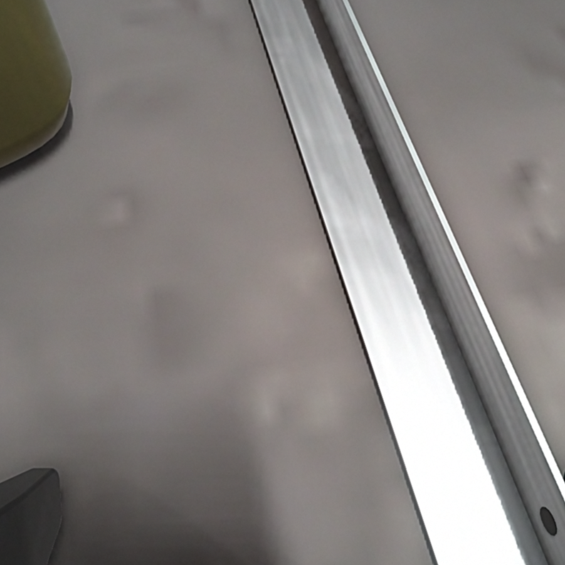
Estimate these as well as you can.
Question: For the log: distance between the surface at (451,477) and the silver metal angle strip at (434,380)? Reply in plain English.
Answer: The Euclidean distance from the surface at (451,477) to the silver metal angle strip at (434,380) measures 0.018 meters.

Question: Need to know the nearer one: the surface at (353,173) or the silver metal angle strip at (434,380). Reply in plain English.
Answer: In the comparison between the surface at (353,173) and the silver metal angle strip at (434,380), the closer to the camera is the silver metal angle strip at (434,380).

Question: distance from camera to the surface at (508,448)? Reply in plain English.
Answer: The surface at (508,448) has a depth from the camera of 0.109 meters.

